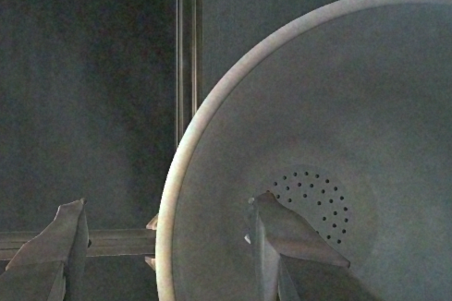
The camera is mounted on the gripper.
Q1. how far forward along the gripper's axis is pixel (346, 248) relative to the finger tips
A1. ~0.045 m

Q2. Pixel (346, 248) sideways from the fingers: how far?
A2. 0.077 m right

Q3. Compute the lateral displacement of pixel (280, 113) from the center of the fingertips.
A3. 0.044 m right

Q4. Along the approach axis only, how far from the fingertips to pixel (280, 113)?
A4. ~0.072 m

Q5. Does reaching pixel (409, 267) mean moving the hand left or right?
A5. right

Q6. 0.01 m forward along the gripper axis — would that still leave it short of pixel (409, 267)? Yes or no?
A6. yes

